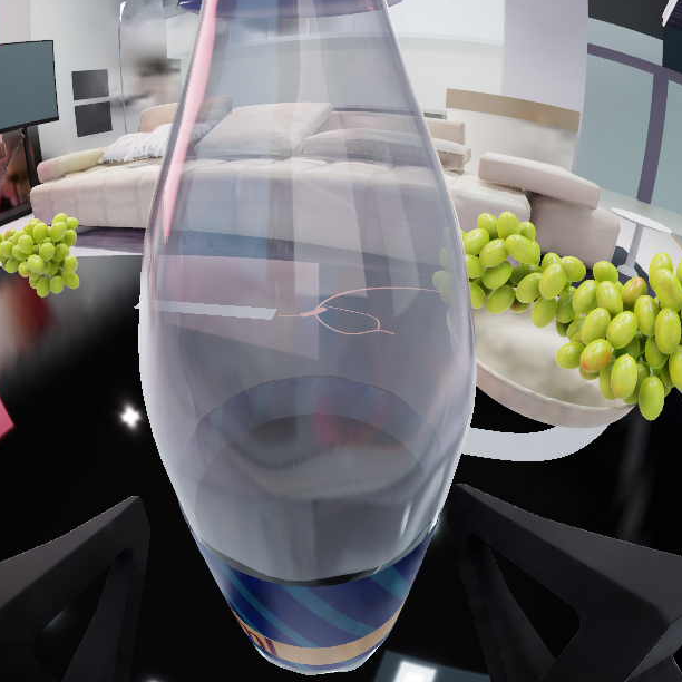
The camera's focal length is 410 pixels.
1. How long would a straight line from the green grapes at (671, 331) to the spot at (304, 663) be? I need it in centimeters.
Roughly 28 centimetres.
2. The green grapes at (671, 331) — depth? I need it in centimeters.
Roughly 21 centimetres.
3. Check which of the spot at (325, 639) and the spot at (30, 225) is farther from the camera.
The spot at (30, 225).
